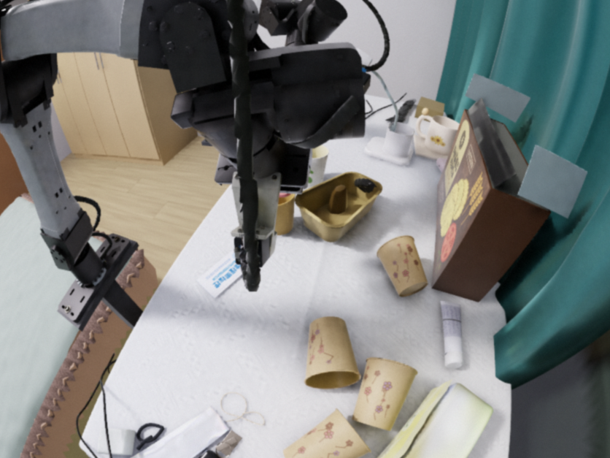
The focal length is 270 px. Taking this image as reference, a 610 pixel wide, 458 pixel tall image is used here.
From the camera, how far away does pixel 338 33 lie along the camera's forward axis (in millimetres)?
1492

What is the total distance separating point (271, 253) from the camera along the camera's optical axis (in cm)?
29.0

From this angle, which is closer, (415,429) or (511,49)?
(415,429)

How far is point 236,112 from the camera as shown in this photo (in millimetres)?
97

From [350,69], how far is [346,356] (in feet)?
0.96

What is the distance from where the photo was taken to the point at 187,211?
1664 mm

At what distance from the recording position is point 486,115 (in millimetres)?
372

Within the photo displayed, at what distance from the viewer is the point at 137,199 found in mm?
1760

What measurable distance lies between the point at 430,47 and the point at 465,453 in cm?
197.6

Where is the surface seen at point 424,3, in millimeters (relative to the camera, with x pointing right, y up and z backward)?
(733, 1428, -1172)

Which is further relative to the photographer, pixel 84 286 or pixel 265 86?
pixel 84 286

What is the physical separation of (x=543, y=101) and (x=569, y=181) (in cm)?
34.1

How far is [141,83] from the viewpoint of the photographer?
5.045 feet

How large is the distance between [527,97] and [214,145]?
2.025 feet

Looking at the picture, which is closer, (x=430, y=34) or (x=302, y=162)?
(x=302, y=162)

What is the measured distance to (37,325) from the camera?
57.8cm

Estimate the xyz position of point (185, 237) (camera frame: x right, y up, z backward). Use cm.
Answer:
(-71.0, -4.5, -150.9)
